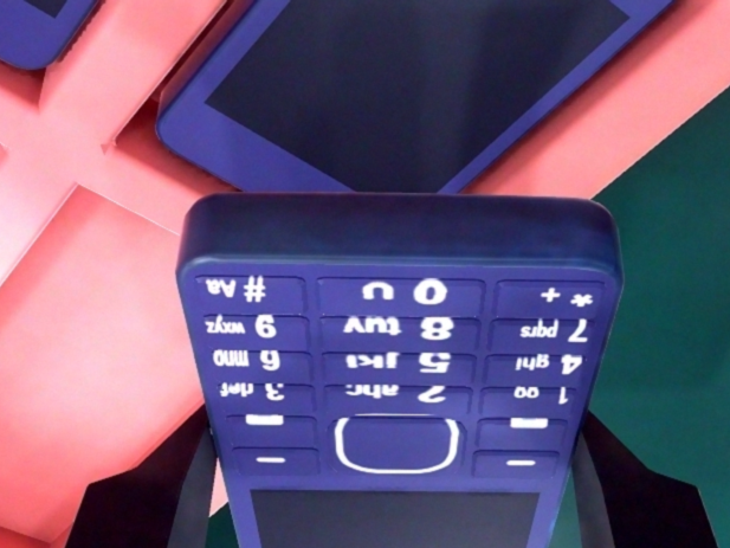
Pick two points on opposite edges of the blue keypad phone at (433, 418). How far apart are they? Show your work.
Actual size ≈ 5.4 cm
Endpoints: (208, 416), (584, 420)
Apparent size = √((584 − 208)² + (420 − 416)²) = 376 px
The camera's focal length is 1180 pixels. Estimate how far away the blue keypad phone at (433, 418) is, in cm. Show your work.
Distance from the camera = focal length × actual size / apparent size = 1180 × 5.4 / 376 = 16.9 cm
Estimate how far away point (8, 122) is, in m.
0.205
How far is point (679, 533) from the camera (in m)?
0.144
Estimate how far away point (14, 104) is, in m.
0.203
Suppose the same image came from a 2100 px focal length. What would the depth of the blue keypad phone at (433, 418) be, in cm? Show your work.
Distance from the camera = focal length × actual size / apparent size = 2100 × 5.4 / 376 = 30.2 cm
